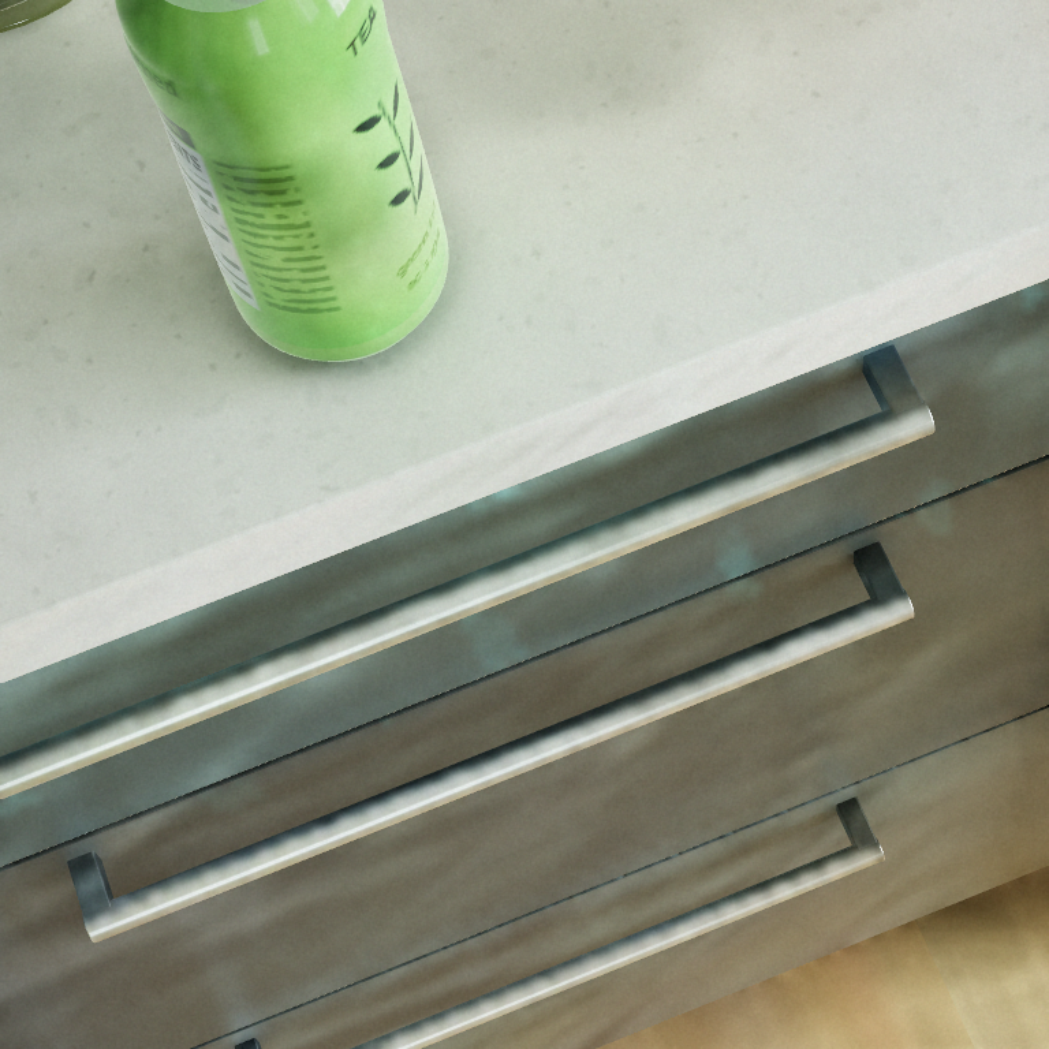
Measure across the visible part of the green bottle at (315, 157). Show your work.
True size: about 6.4 cm
Edge pixels: (190, 192), (417, 129)
Size in pixels = sqrt((417 - 190)^2 + (192 - 129)^2) = 236 px
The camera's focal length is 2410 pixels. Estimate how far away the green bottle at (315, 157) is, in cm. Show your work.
Depth = focal length * true size / size in pixels = 2410 * 6.4 / 236 = 65.4 cm
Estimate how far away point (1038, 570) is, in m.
1.023
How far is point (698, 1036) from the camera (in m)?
1.531
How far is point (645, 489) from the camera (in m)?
0.814
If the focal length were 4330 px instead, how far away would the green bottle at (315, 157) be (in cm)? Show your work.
Depth = focal length * true size / size in pixels = 4330 * 6.4 / 236 = 117.4 cm
